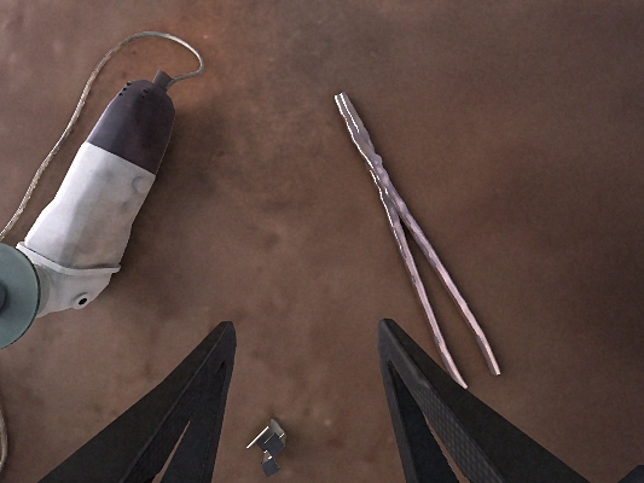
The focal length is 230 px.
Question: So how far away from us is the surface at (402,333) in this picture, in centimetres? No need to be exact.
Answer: I'd estimate 9 centimetres.

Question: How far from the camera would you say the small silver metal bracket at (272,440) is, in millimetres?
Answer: 230 millimetres or so.

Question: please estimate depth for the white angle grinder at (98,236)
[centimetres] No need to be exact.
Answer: It's roughly 20 centimetres from the lens.

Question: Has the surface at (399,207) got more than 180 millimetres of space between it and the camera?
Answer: yes

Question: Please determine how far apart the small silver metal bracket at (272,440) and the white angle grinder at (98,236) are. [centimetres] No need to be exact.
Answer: I'd say 28 centimetres.

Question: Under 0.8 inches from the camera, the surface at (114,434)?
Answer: no

